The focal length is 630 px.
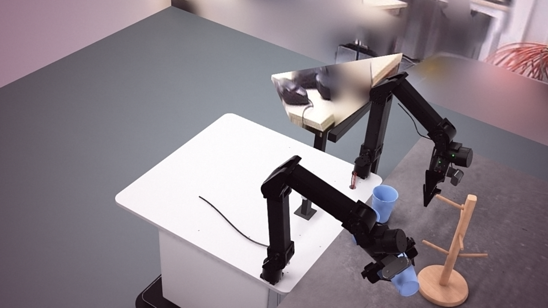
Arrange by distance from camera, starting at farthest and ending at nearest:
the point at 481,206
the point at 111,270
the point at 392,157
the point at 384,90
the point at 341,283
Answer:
the point at 392,157 → the point at 111,270 → the point at 481,206 → the point at 384,90 → the point at 341,283

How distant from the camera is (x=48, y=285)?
2.802m

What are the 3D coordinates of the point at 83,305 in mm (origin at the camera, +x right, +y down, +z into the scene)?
(-824, 655, 2728)

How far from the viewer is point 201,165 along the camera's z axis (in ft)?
7.646

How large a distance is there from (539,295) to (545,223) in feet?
1.168

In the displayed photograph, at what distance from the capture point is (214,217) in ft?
6.944

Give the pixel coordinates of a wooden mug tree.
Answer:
(451, 286)

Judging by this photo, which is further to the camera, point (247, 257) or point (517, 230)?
point (517, 230)

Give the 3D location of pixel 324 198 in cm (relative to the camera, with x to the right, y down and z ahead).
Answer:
(13.0, 11.5, 162.6)

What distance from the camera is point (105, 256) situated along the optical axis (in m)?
2.956

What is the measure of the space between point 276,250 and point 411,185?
72.2cm

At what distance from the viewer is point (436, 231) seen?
2128 millimetres

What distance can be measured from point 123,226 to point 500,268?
183.8cm

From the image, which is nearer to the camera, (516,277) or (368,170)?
(516,277)

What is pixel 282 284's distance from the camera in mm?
1905

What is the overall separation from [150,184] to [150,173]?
0.204ft

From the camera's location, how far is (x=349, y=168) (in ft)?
7.799

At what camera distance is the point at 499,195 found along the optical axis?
230.1cm
